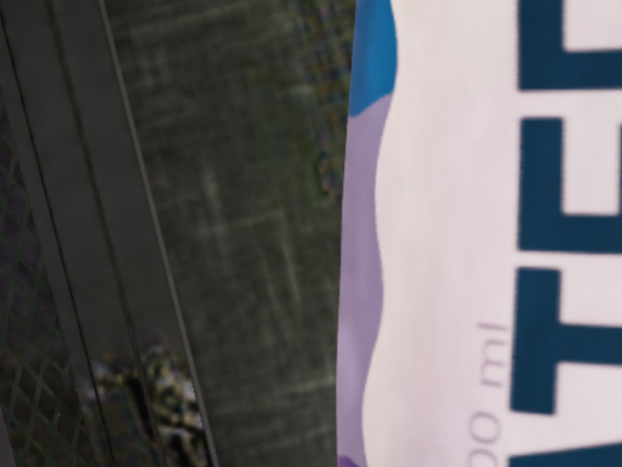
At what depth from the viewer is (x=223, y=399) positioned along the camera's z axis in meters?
0.698

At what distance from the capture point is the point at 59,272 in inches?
22.89

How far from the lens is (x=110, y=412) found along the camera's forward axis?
1.923ft

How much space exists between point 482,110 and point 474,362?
23 mm

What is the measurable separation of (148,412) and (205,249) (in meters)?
0.123

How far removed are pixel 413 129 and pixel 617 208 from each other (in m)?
0.022

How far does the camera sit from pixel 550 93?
0.131 metres

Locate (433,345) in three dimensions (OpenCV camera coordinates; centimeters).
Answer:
(1.2, 1.1, 13.9)

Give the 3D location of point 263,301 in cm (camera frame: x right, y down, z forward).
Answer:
(-2.3, 3.2, 69.3)

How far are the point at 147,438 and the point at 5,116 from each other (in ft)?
0.612

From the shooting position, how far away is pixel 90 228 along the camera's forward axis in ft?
1.898

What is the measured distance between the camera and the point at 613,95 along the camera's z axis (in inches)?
5.04

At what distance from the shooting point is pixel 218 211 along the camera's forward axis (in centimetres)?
68.9

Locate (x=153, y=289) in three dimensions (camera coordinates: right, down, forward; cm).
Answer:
(-6.3, 2.2, 58.1)

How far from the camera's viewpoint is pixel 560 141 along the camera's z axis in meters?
0.130

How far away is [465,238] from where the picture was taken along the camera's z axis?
13.6 centimetres
